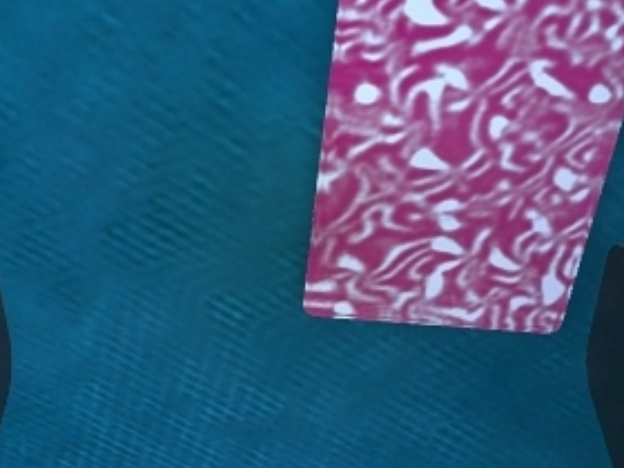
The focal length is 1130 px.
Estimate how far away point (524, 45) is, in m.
0.21
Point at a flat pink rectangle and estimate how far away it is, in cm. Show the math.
Pixel: (475, 219)
Edge pixels: (325, 121), (612, 154)
Apparent size = √((612 - 325)² + (154 - 121)²) = 289 px
Actual size ≈ 5.7 cm
Distance = focal length · actual size / apparent size = 1130 · 5.7 / 289 = 22.3 cm
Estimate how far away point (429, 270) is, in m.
0.24
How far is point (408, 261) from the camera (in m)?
0.24
